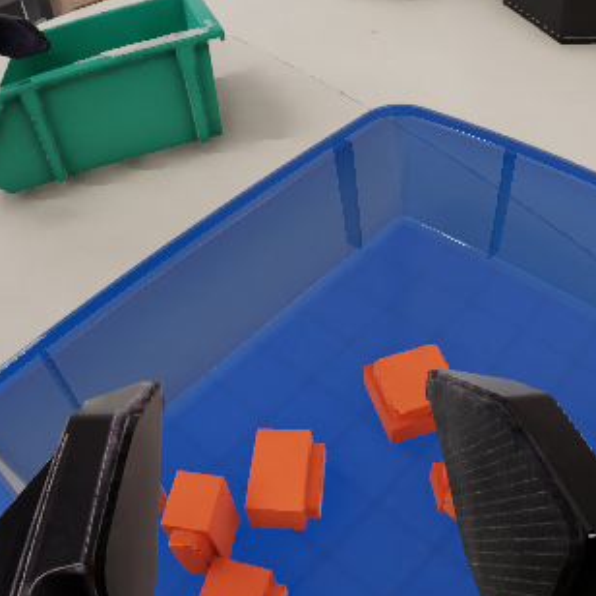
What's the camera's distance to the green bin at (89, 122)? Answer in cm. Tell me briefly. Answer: Around 36.0 centimeters.
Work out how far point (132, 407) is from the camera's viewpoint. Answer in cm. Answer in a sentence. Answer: Point (132, 407) sits about 7.5 centimeters away.
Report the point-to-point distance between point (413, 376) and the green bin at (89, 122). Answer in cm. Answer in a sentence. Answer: It comes to 26.4 centimeters.
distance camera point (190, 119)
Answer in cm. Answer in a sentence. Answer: It's about 38.1 centimeters away.
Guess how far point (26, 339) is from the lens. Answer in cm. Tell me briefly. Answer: Somewhere near 27.8 centimeters.
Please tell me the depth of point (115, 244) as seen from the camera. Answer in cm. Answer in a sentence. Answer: The depth is 32.4 centimeters.
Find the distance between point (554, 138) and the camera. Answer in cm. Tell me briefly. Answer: Maybe 36.6 centimeters.
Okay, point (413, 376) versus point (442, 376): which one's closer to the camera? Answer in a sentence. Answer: Point (442, 376) is closest.
